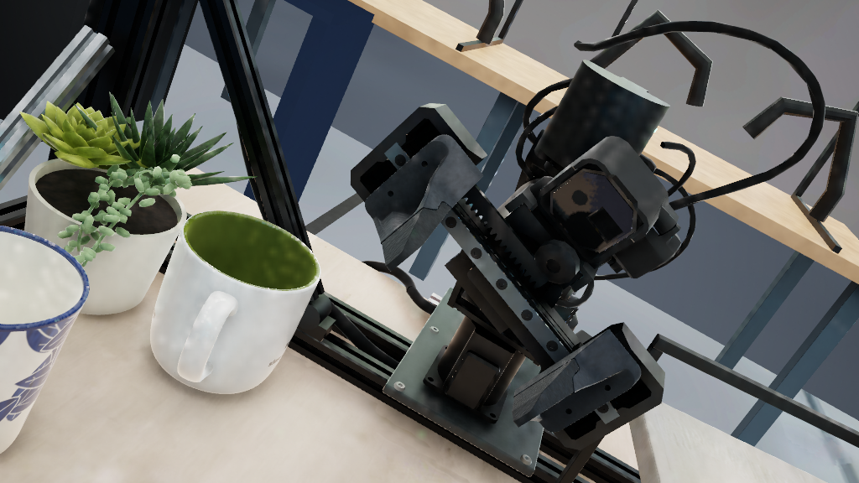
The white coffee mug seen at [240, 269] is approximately 9.2 centimeters in width.
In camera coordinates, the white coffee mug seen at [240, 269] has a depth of 56.1 centimeters.
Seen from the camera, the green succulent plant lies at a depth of 49.9 centimeters.
